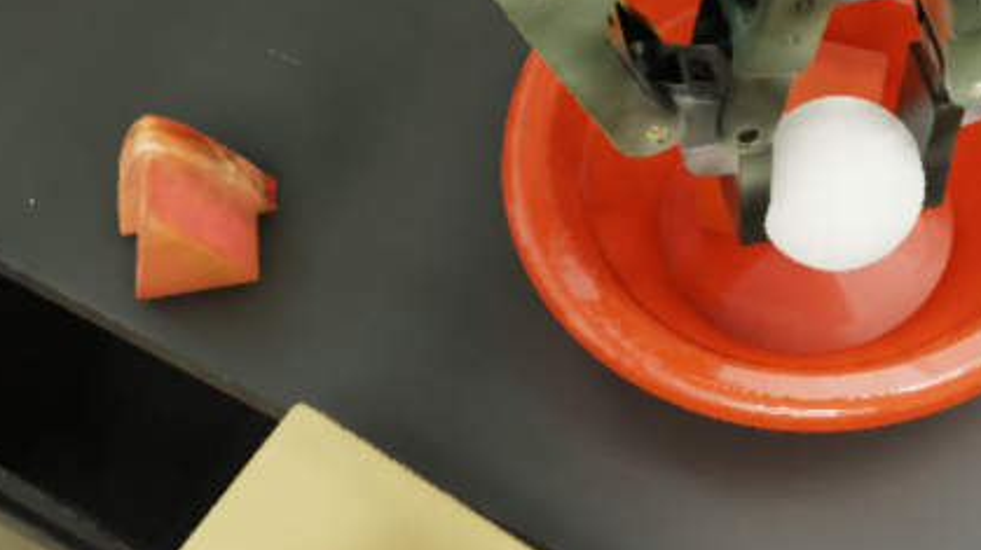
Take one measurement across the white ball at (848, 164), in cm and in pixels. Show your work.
Real size ≈ 3.8 cm
Edges: (839, 271), (854, 98)
Size in pixels = sqrt((854 - 839)^2 + (271 - 98)^2) = 174 px
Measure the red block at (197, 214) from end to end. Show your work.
Real size ≈ 5.0 cm
Edges: (197, 131), (197, 290)
Size in pixels = 290 - 131 = 159 px
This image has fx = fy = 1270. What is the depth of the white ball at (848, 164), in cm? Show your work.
Depth = focal length * real size / size in pixels = 1270 * 3.8 / 174 = 27.7 cm
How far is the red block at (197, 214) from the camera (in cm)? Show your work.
Depth = focal length * real size / size in pixels = 1270 * 5.0 / 159 = 39.9 cm
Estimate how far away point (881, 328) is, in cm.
38.4
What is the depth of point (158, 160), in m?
0.38
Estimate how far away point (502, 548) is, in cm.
33.9
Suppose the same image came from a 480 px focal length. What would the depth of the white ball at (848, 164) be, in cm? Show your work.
Depth = focal length * real size / size in pixels = 480 * 3.8 / 174 = 10.5 cm
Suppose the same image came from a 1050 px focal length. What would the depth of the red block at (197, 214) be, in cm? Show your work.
Depth = focal length * real size / size in pixels = 1050 * 5.0 / 159 = 33.0 cm
